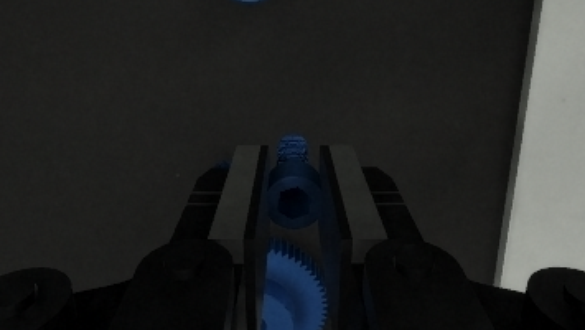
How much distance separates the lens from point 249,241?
0.065 meters

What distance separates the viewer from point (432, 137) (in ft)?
0.609

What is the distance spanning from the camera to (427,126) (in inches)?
7.22

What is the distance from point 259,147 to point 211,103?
9.1cm

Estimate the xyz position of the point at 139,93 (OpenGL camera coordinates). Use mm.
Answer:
(-61, 30, -177)

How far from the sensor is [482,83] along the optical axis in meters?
0.176

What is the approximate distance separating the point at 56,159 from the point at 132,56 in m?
0.057

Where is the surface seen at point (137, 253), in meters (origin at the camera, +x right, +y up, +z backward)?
(-0.069, -0.038, -0.209)

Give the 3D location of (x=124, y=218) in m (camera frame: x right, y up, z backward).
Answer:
(-0.073, -0.022, -0.201)

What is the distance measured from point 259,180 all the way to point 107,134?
12.6cm

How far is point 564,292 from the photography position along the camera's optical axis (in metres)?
0.053

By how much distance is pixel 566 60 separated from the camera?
0.166 meters

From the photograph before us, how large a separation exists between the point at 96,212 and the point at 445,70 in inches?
6.24

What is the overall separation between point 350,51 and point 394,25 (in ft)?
0.064

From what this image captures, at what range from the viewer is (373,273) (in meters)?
0.057

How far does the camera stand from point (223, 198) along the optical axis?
0.247 feet

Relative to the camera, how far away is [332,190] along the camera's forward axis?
0.256 feet
